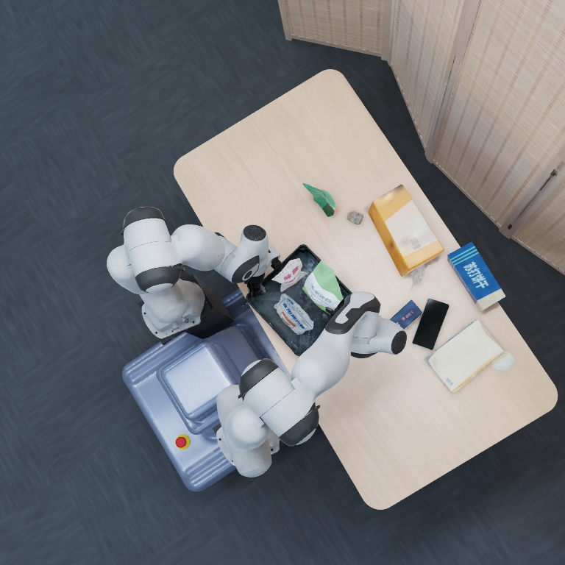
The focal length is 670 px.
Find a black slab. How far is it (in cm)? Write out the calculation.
Pixel: (427, 318)
Edge pixels: (422, 347), (439, 301)
Size in pixels = √((439 − 422)² + (347 − 301)²) = 49 px
Real size ≈ 16.2 cm
Distance from the camera = focal length × real size ÷ size in pixels = 670 × 16.2 ÷ 49 = 221.5 cm
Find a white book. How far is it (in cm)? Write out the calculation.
Pixel: (475, 356)
Edge pixels: (438, 376), (489, 334)
Size in pixels = √((489 − 438)² + (376 − 334)²) = 66 px
Real size ≈ 21.4 cm
Distance from the camera = focal length × real size ÷ size in pixels = 670 × 21.4 ÷ 66 = 217.2 cm
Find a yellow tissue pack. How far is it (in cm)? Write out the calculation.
Pixel: (404, 245)
Edge pixels: (380, 196), (424, 265)
Size in pixels = √((424 − 380)² + (265 − 196)²) = 82 px
Real size ≈ 27.1 cm
Distance from the camera = focal length × real size ÷ size in pixels = 670 × 27.1 ÷ 82 = 221.4 cm
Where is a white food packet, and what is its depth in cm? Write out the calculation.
Pixel: (296, 322)
Edge pixels: (279, 301), (308, 330)
Size in pixels = √((308 − 279)² + (330 − 301)²) = 41 px
Real size ≈ 13.7 cm
Distance from the camera = focal length × real size ÷ size in pixels = 670 × 13.7 ÷ 41 = 223.9 cm
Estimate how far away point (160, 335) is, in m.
2.29
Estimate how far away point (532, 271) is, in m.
2.89
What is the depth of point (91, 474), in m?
2.97
